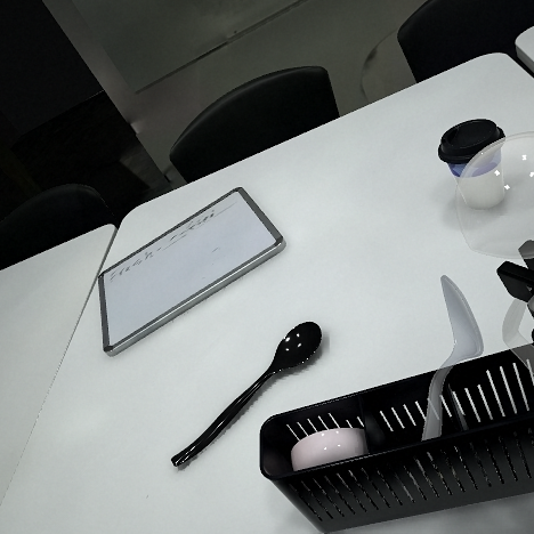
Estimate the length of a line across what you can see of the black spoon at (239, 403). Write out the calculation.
True span: about 24.4 cm
Edge pixels: (177, 466), (318, 325)
Span in pixels = sqrt((318 - 177)^2 + (466 - 325)^2) = 199 px
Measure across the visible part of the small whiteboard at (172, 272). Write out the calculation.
True span: about 35.7 cm
Edge pixels: (101, 318), (265, 215)
Span in pixels = sqrt((265 - 101)^2 + (318 - 215)^2) = 194 px
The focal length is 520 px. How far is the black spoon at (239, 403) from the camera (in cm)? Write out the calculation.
Distance = focal length * true span / span in pixels = 520 * 24.4 / 199 = 63.8 cm
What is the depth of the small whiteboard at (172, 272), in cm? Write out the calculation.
Distance = focal length * true span / span in pixels = 520 * 35.7 / 194 = 95.7 cm
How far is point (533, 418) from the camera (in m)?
0.365
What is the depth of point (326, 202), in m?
0.911
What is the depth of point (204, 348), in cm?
77.3
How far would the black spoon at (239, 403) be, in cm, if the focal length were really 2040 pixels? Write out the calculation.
Distance = focal length * true span / span in pixels = 2040 * 24.4 / 199 = 250.1 cm
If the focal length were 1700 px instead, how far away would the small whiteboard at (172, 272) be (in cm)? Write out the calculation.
Distance = focal length * true span / span in pixels = 1700 * 35.7 / 194 = 312.8 cm
